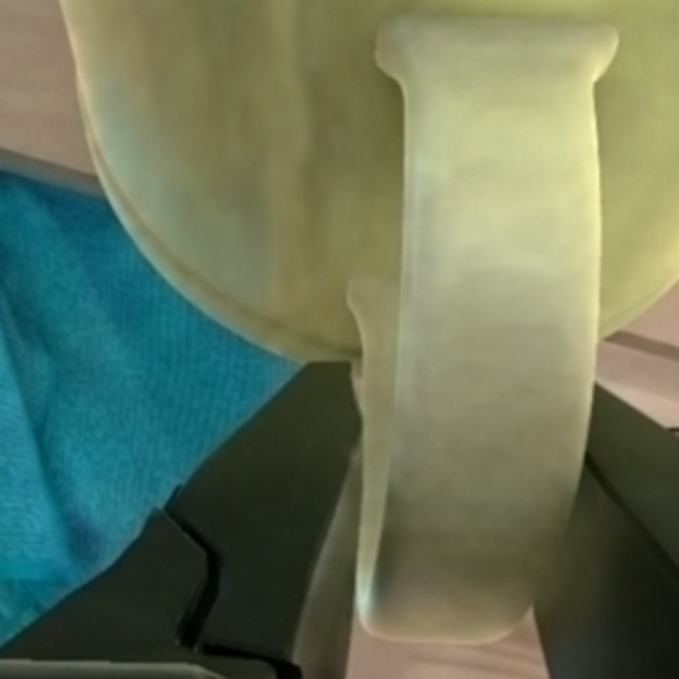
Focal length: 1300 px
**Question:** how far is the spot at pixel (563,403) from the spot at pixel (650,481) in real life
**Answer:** approx. 9 mm

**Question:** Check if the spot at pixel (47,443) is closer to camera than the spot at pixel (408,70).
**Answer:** nope

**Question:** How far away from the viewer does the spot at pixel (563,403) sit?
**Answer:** approx. 84 mm

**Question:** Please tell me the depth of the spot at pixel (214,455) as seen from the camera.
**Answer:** approx. 87 mm

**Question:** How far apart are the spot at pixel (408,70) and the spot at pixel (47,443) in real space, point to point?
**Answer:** approx. 275 mm

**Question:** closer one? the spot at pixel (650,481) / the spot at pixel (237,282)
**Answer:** the spot at pixel (650,481)

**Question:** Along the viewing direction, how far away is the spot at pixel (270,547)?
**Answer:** approx. 74 mm

